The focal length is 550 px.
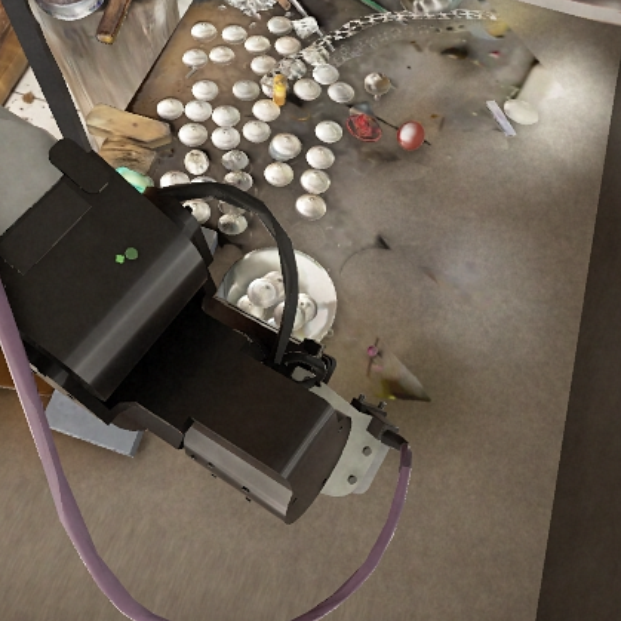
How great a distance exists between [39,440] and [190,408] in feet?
0.201

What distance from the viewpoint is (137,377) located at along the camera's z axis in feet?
0.777

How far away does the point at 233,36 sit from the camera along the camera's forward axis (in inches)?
24.97

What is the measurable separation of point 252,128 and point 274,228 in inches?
14.82

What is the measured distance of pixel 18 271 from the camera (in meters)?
0.185

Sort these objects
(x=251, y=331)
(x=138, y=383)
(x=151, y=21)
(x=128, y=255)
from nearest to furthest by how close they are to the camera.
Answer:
(x=128, y=255) → (x=138, y=383) → (x=251, y=331) → (x=151, y=21)

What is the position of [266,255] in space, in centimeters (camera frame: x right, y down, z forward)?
(-4.1, -4.9, 51.2)

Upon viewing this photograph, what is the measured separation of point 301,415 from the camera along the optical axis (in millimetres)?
221

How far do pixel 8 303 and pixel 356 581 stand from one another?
20.7 cm

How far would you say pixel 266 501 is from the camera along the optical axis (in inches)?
9.27

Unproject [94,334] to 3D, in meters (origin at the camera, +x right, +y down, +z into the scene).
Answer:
(-0.077, 0.009, 0.194)

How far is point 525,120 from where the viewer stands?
2.041ft

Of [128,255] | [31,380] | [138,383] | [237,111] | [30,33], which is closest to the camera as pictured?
[31,380]

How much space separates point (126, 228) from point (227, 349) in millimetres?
67

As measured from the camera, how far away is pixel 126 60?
3.119ft

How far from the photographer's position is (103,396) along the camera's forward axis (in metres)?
0.206

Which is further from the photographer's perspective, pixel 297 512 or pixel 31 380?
pixel 297 512

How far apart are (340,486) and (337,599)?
0.245 feet

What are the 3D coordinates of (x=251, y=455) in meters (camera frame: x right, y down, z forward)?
(-0.024, 0.058, 0.214)

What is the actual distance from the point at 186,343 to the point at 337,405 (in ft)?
0.380

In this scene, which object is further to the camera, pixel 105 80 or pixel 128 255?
pixel 105 80

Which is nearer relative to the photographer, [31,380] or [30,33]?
[31,380]

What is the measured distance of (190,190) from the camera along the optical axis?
0.751 feet
